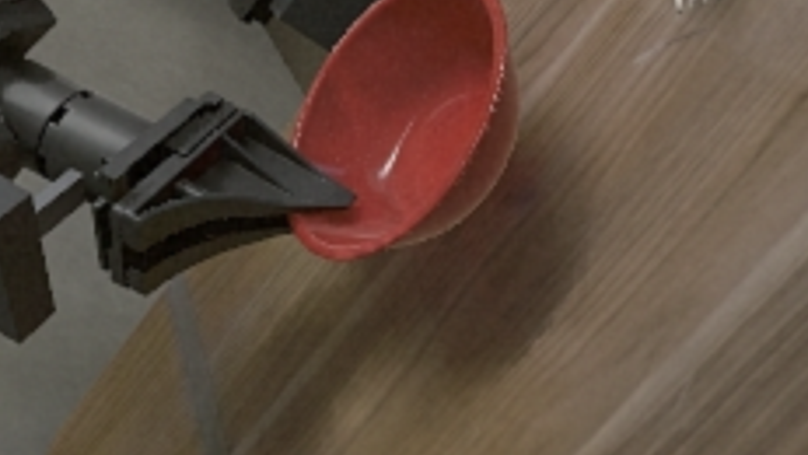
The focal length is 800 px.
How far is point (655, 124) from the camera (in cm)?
38.5
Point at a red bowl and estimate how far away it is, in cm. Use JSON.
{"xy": [407, 141], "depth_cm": 47.2}
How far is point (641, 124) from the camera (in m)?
0.391
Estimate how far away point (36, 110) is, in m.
0.431
